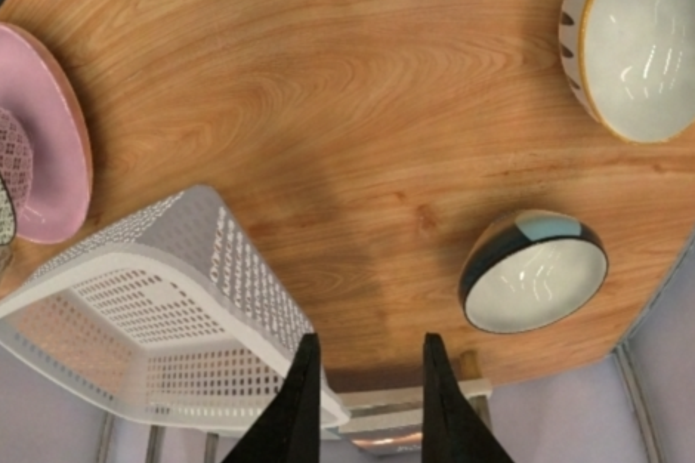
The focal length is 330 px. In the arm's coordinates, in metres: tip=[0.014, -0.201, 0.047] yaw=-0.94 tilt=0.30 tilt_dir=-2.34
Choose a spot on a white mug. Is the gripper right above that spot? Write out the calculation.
White mug: at (6, 261)
Where the gripper would land: (365, 165)
Error right in the image ≈ -0.422 m
Error up in the image ≈ -0.034 m
Image right, in the arm's axes = (cos(yaw), sin(yaw)) = (cos(-0.94), sin(-0.94)) = (0.590, -0.808)
Image up, in the arm's axes = (-sin(yaw), cos(yaw)) = (0.808, 0.590)
Move = error right · image right + error up · image up = -0.422 · (0.590, -0.808) + (-0.034) · (0.808, 0.590) = (-0.276, 0.321) m
Target = tip + move = (0.014, -0.201) + (-0.276, 0.321) = (-0.262, 0.120) m
Distance to move = √((-0.276)² + 0.321²) = 0.423 m
Lined up (within 0.02 m)? 0.423 ≥ 0.02, so no
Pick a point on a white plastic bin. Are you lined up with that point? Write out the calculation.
White plastic bin: at (188, 247)
Where the gripper would land: (365, 165)
Error right in the image ≈ -0.088 m
Error up in the image ≈ 0.012 m, after correcting for the viewing angle (in raw pixels, the point is below the landing spot)
Image right, in the arm's axes = (cos(yaw), sin(yaw)) = (cos(-0.94), sin(-0.94)) = (0.590, -0.808)
Image up, in the arm's axes = (-sin(yaw), cos(yaw)) = (0.808, 0.590)
Move = error right · image right + error up · image up = -0.088 · (0.590, -0.808) + 0.012 · (0.808, 0.590) = (-0.042, 0.078) m
Target = tip + move = (0.014, -0.201) + (-0.042, 0.078) = (-0.028, -0.123) m
Distance to move = √((-0.042)² + 0.078²) = 0.089 m
Lined up (within 0.02 m)? 0.089 ≥ 0.02, so no
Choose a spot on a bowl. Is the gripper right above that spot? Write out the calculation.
Bowl: at (559, 278)
Where the gripper would land: (365, 165)
Error right in the image ≈ 0.162 m
Error up in the image ≈ -0.086 m
Image right, in the arm's axes = (cos(yaw), sin(yaw)) = (cos(-0.94), sin(-0.94)) = (0.590, -0.808)
Image up, in the arm's axes = (-sin(yaw), cos(yaw)) = (0.808, 0.590)
Move = error right · image right + error up · image up = 0.162 · (0.590, -0.808) + (-0.086) · (0.808, 0.590) = (0.026, -0.182) m
Target = tip + move = (0.014, -0.201) + (0.026, -0.182) = (0.040, -0.383) m
Distance to move = √(0.026² + (-0.182)²) = 0.184 m
Lined up (within 0.02 m)? 0.184 ≥ 0.02, so no
